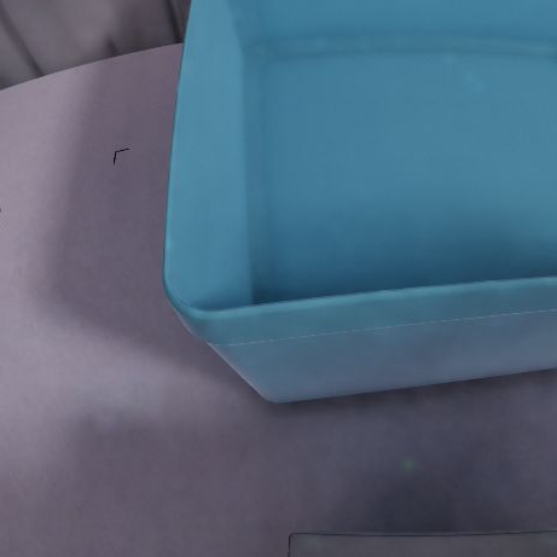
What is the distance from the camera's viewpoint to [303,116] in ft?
0.911

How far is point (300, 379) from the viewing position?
0.167 m

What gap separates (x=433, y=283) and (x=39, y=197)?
0.230 meters

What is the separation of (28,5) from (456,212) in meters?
0.318

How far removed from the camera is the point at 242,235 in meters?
0.216

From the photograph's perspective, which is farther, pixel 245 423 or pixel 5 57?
pixel 5 57

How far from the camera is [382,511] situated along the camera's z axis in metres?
0.178

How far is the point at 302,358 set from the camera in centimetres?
14.3

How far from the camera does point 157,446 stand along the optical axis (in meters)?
0.201

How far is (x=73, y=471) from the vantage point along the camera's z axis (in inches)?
7.81

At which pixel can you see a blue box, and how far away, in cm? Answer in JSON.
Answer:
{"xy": [503, 163], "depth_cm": 25.0}

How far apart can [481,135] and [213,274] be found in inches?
7.39

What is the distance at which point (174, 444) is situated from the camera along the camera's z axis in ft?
0.657

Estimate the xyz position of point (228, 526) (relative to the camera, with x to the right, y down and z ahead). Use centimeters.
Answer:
(-2.2, 9.8, 18.1)

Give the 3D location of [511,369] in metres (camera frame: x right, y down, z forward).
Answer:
(0.096, 0.035, 0.187)

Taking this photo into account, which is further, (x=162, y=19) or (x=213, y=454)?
(x=162, y=19)

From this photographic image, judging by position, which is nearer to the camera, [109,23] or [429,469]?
[429,469]

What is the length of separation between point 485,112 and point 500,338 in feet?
0.599
